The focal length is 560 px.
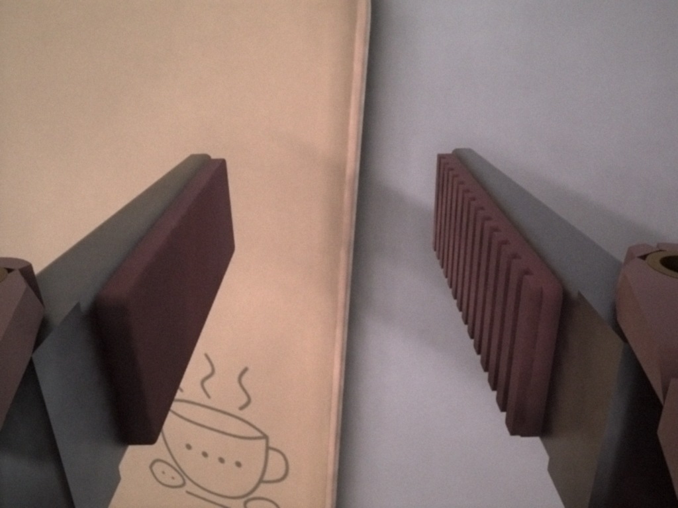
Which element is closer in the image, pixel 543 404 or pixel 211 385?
pixel 543 404

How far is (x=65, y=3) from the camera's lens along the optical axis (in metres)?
0.188

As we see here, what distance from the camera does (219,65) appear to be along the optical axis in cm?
17.4

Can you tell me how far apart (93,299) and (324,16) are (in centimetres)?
12.6

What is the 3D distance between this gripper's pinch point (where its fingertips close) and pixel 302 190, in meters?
0.067

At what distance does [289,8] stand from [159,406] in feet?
0.427

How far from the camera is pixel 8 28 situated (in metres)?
0.201

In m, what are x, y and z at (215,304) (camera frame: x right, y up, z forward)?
(-0.045, -0.019, 0.204)

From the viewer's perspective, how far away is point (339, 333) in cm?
17.2

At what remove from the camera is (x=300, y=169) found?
17.4cm

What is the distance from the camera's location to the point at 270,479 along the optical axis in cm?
22.1

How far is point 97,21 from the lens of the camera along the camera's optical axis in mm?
186

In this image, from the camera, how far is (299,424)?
20.7 cm

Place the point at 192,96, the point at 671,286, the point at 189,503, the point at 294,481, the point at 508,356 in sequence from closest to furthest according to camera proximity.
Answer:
1. the point at 671,286
2. the point at 508,356
3. the point at 192,96
4. the point at 294,481
5. the point at 189,503

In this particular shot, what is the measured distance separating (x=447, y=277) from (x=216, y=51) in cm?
11.5

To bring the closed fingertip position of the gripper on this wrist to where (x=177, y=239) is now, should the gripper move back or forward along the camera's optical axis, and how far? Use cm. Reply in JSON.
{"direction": "back", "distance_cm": 3.7}

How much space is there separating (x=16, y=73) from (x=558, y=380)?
0.722ft

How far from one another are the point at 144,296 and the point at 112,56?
0.511 feet

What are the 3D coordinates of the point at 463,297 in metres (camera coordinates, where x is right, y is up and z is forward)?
(0.019, -0.007, 0.086)

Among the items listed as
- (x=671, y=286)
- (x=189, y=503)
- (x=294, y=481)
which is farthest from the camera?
(x=189, y=503)

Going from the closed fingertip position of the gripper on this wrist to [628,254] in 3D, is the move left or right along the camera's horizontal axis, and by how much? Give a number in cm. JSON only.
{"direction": "right", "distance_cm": 2.6}

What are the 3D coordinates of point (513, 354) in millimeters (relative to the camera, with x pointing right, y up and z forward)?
(19, -11, 62)

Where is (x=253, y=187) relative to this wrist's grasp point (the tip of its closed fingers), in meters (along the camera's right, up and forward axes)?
(-0.027, 0.012, 0.072)

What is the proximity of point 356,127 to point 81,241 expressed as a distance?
96mm

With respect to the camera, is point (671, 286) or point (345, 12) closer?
point (671, 286)

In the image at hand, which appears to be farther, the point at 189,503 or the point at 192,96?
the point at 189,503

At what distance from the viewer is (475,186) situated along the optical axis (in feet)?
0.283
